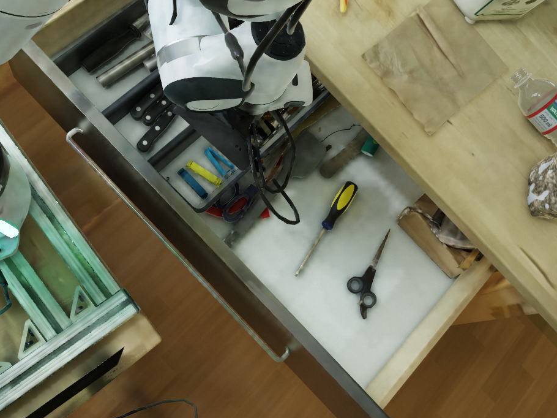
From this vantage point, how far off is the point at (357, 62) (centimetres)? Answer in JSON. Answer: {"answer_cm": 92.0}
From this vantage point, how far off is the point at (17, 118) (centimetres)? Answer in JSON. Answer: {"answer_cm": 165.4}
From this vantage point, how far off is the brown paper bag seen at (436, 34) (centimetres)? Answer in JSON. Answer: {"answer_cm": 96.6}
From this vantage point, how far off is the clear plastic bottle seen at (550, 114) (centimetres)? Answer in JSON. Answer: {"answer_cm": 92.4}
